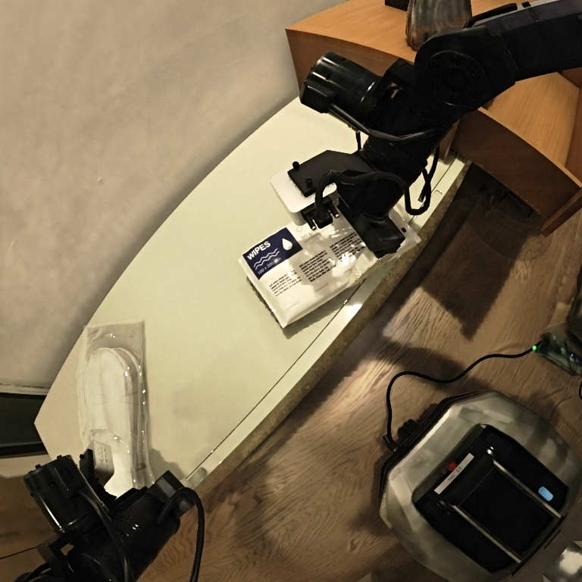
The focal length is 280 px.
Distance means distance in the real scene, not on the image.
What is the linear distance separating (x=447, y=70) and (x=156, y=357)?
18.40 inches

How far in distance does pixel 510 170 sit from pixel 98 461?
637 millimetres

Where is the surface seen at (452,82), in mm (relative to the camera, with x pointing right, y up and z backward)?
(104, 134, -128)

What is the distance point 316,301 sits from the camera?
0.31 metres

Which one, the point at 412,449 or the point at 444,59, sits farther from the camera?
the point at 412,449

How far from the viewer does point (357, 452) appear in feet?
2.58

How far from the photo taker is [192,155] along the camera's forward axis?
0.44 meters

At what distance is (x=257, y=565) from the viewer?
0.71 m

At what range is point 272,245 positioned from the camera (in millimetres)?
321

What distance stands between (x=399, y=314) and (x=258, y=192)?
25.62 inches

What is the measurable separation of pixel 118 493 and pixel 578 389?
1.43 m

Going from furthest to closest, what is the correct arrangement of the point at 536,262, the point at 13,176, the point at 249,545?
the point at 536,262, the point at 249,545, the point at 13,176

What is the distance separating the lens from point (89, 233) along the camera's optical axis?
36.9cm

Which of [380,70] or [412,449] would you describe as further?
[412,449]

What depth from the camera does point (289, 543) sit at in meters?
0.73

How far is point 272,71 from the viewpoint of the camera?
0.42 metres

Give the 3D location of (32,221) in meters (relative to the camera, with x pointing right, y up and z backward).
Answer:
(-0.359, 0.096, -0.271)

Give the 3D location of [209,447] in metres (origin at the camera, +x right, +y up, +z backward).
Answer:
(-0.111, -0.213, -0.338)

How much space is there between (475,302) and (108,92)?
1088 millimetres

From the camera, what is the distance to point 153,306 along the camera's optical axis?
0.41m

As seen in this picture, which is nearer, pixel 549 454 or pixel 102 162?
pixel 102 162

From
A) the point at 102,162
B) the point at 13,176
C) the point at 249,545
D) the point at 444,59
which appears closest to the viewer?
the point at 444,59

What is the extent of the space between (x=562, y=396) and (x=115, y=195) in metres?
1.43
